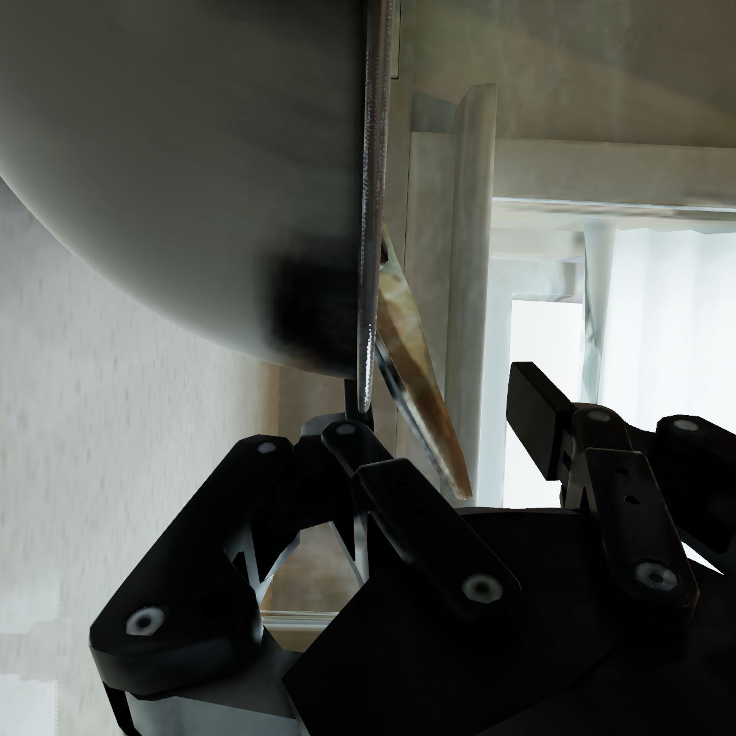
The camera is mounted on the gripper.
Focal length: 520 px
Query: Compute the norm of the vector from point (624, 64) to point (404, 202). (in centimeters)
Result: 24.1
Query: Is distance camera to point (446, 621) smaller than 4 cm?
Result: No.
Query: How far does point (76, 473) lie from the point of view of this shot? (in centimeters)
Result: 14.1
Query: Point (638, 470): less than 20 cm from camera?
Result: Yes.
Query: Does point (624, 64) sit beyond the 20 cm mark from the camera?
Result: Yes.
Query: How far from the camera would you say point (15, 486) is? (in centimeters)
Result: 11.7
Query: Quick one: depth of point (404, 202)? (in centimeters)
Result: 46.0
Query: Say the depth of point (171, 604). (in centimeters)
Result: 7.9
